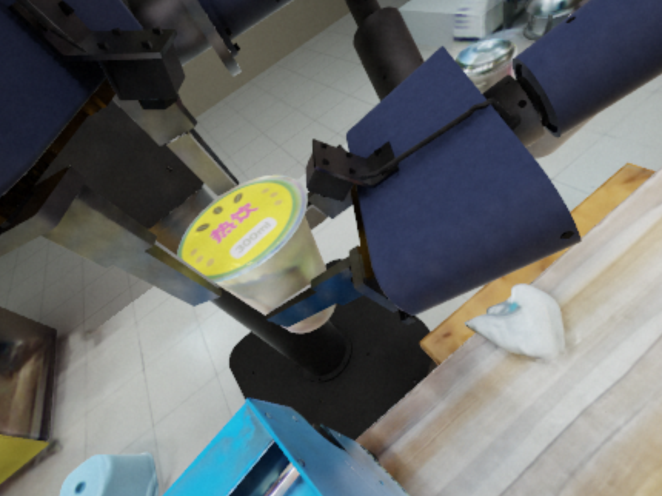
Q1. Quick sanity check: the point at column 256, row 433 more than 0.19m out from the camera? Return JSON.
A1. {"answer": true}

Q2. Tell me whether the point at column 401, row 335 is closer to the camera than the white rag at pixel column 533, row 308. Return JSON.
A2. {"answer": false}

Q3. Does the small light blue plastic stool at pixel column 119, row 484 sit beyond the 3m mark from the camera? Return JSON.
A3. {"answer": false}

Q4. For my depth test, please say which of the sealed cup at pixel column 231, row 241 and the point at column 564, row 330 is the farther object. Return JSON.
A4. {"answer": "point at column 564, row 330"}

